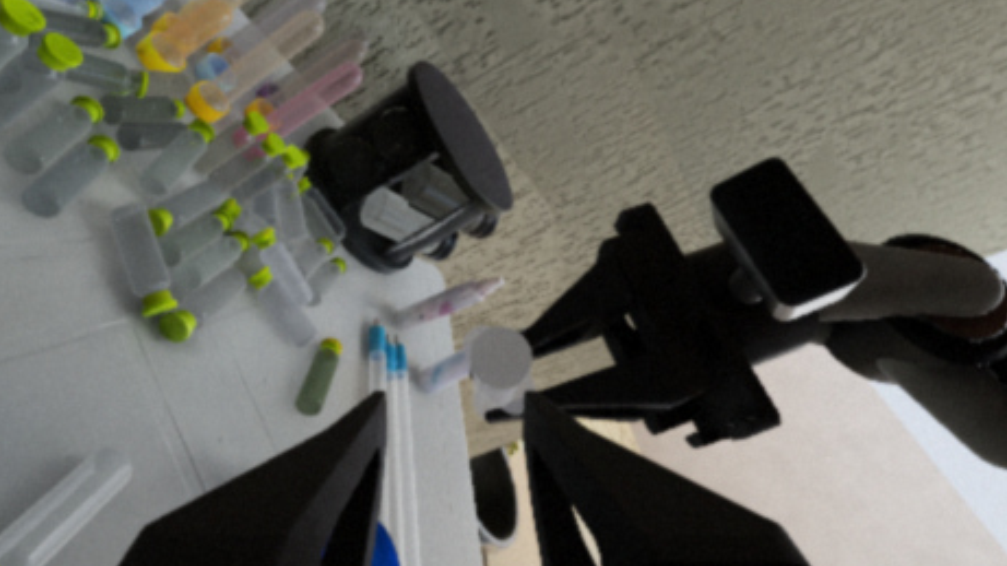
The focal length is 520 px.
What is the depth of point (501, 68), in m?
0.69
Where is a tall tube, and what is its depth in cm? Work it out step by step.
Location: (293, 38)
Endpoints: (205, 102), (321, 19)
Span in pixels = √((321 - 205)² + (102 - 19)²) = 143 px
Actual span ≈ 11.5 cm
Depth = focal length × actual span / span in pixels = 520 × 11.5 / 143 = 41.8 cm
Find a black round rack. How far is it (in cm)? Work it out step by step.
Location: (427, 99)
Endpoints: (369, 107), (442, 240)
Span in pixels = √((442 - 369)² + (240 - 107)²) = 152 px
Actual span ≈ 15.5 cm
Depth = focal length × actual span / span in pixels = 520 × 15.5 / 152 = 53.0 cm
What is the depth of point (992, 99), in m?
0.80
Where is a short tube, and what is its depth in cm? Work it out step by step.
Location: (188, 36)
Endpoints: (160, 56), (222, 1)
Span in pixels = √((222 - 160)² + (56 - 1)²) = 83 px
Actual span ≈ 6.4 cm
Depth = focal length × actual span / span in pixels = 520 × 6.4 / 83 = 40.1 cm
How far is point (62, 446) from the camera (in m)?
0.23
